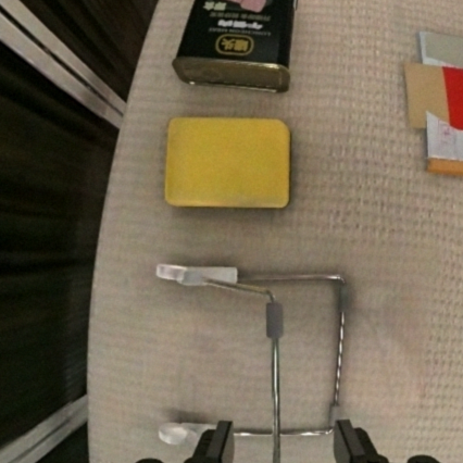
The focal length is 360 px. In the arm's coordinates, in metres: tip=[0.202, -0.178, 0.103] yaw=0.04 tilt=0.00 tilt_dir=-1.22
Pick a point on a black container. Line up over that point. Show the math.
Black container: at (220, 40)
Spot straight below the gripper: (280, 359)
Offset right in the image: about -0.048 m
Offset up in the image: about 0.252 m
Image right, in the arm's axes = (cos(yaw), sin(yaw)) = (cos(0.04), sin(0.04)) = (0.999, 0.040)
Image up, in the arm's axes = (-sin(yaw), cos(yaw)) = (-0.040, 0.999)
Move = offset right * image right + offset up * image up = -0.048 * (0.999, 0.040) + 0.252 * (-0.040, 0.999) = (-0.058, 0.250) m
Target = tip + move = (0.202, -0.178) + (-0.058, 0.250) = (0.144, 0.072) m
Length of the move = sqrt((-0.058)^2 + 0.250^2) = 0.257 m
Lined up already (within 0.02 m)? 0.257 >= 0.02, so no
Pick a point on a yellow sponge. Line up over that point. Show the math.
Yellow sponge: at (251, 160)
Spot straight below the gripper: (280, 359)
Offset right in the image: about -0.022 m
Offset up in the image: about 0.160 m
Image right, in the arm's axes = (cos(yaw), sin(yaw)) = (cos(0.04), sin(0.04)) = (0.999, 0.040)
Image up, in the arm's axes = (-sin(yaw), cos(yaw)) = (-0.040, 0.999)
Move = offset right * image right + offset up * image up = -0.022 * (0.999, 0.040) + 0.160 * (-0.040, 0.999) = (-0.028, 0.159) m
Target = tip + move = (0.202, -0.178) + (-0.028, 0.159) = (0.174, -0.019) m
Length of the move = sqrt((-0.028)^2 + 0.159^2) = 0.161 m
Lined up already (within 0.02 m)? 0.161 >= 0.02, so no
